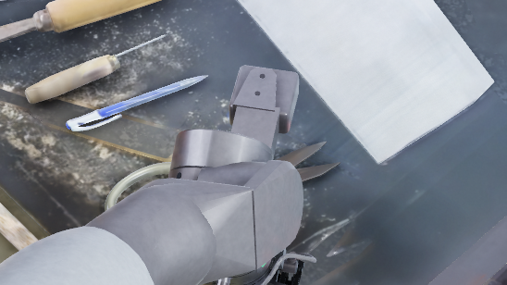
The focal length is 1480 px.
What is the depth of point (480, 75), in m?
1.394
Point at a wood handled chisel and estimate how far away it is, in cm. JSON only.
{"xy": [88, 11], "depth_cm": 142.9}
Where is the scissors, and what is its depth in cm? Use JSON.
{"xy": [124, 182], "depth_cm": 134.8}
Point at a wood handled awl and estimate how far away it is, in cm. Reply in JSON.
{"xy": [66, 82], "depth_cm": 139.8}
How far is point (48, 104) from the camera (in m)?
1.405
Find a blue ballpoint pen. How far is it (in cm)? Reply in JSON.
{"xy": [121, 106], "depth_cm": 139.3}
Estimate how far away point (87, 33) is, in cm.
145.2
